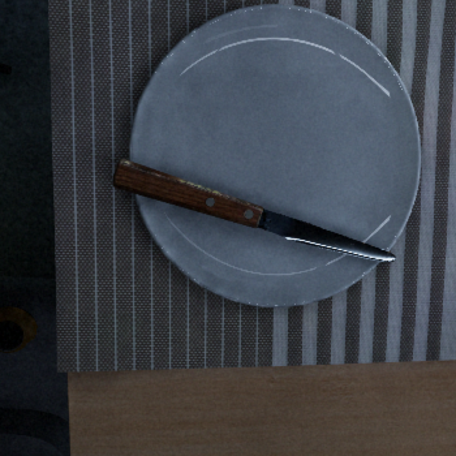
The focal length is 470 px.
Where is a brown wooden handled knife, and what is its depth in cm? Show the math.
Position in the image: (150, 184)
Edge pixels: (114, 172), (394, 254)
Span in the image = sqrt((394 - 114)**2 + (254 - 172)**2) = 292 px
True span ~ 19.9 cm
Depth = focal length * true span / span in the image = 470 * 19.9 / 292 = 32.0 cm
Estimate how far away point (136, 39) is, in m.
0.31
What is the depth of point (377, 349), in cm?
35.9
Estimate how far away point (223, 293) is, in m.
0.32
